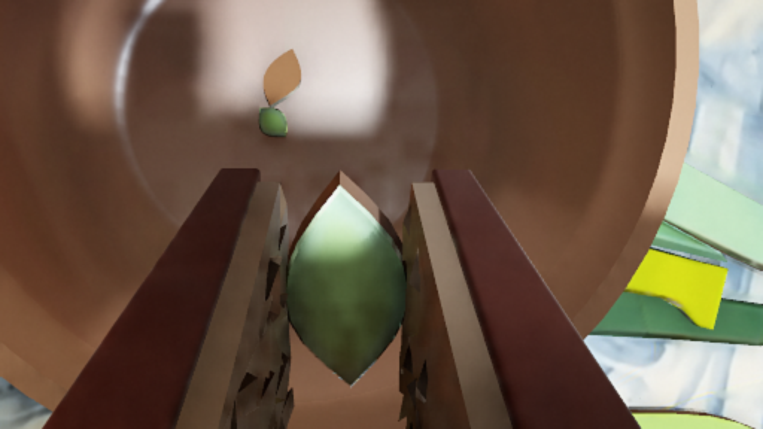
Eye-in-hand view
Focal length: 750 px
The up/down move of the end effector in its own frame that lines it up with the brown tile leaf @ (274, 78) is 1.9 centimeters down.
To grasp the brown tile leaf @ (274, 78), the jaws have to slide left.
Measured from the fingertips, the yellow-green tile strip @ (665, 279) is 24.1 centimeters away.
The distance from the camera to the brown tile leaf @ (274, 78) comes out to 25.5 centimeters.
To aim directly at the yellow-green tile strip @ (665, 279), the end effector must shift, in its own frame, down.
